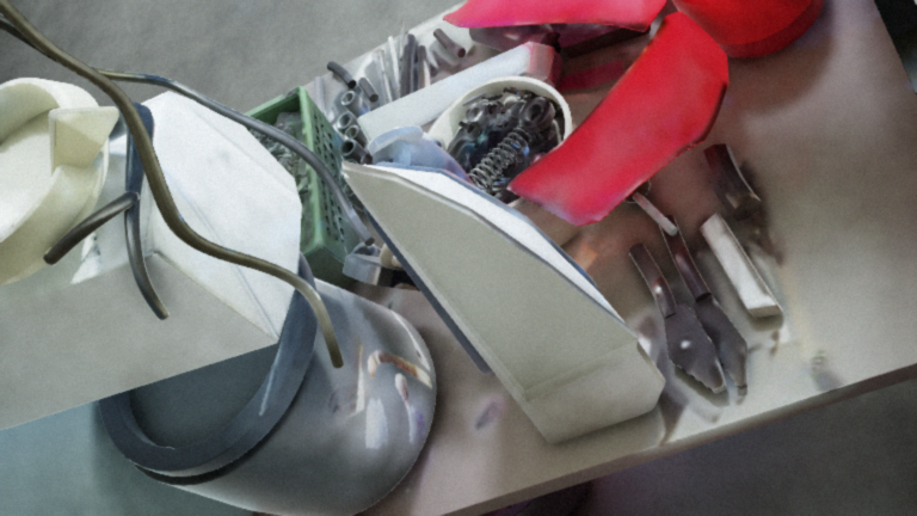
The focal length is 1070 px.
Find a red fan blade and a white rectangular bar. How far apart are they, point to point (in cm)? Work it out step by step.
Red fan blade: pixel (652, 118), depth ≈ 67.5 cm
White rectangular bar: pixel (762, 300), depth ≈ 64.9 cm
Gap across the image ≈ 12.9 cm
Depth gap = 67.5 - 64.9 = 2.6 cm
Distance = sqrt(gap across the image^2 + depth gap^2) = sqrt(12.9^2 + 2.6^2) = 13.2 cm
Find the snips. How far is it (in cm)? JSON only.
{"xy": [690, 346], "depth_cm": 66.5}
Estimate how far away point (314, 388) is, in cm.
64.5
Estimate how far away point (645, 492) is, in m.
1.218
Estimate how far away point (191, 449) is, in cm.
63.2
